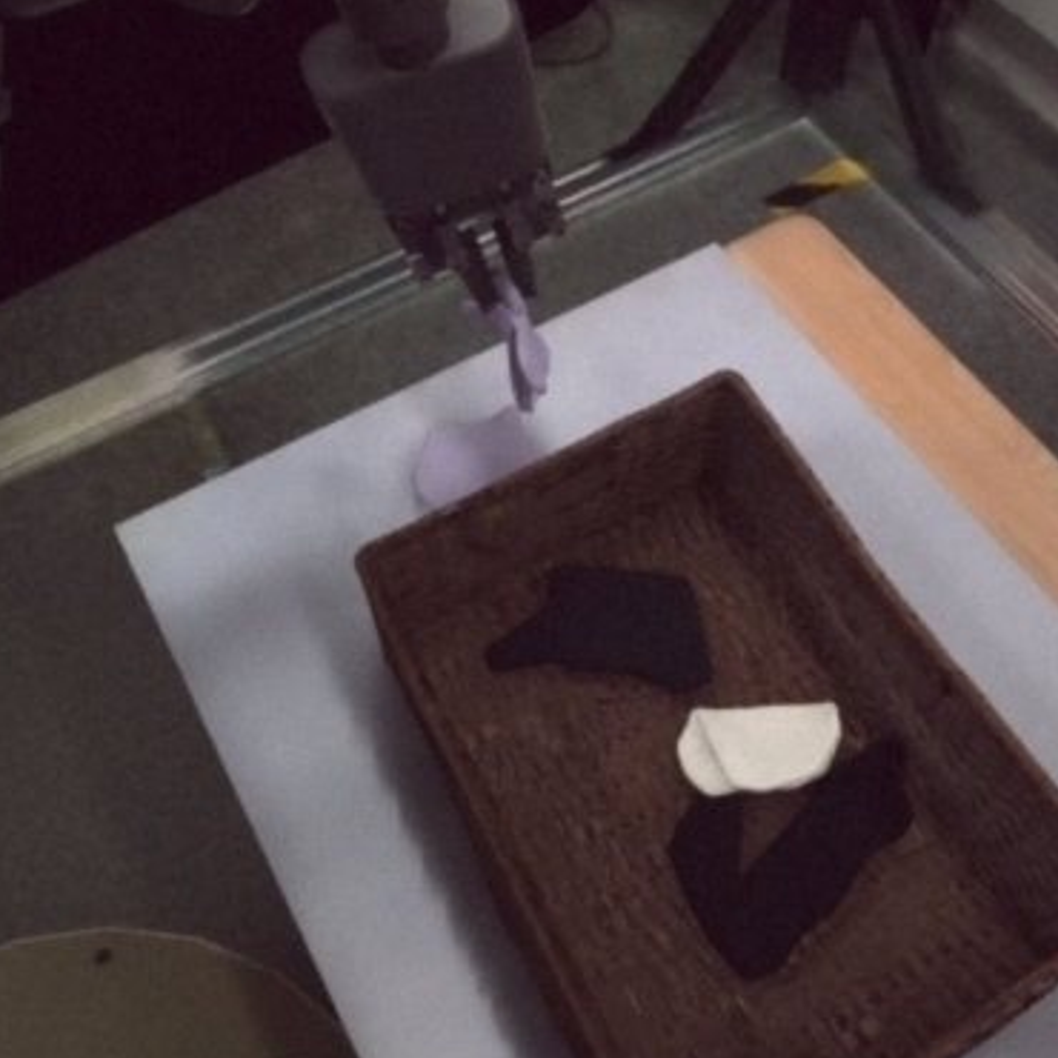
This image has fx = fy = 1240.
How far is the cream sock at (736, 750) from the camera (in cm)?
74.1
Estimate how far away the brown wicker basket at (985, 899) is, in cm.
67.1
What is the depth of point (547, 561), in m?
0.835
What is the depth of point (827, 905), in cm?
69.4
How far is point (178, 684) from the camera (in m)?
1.467
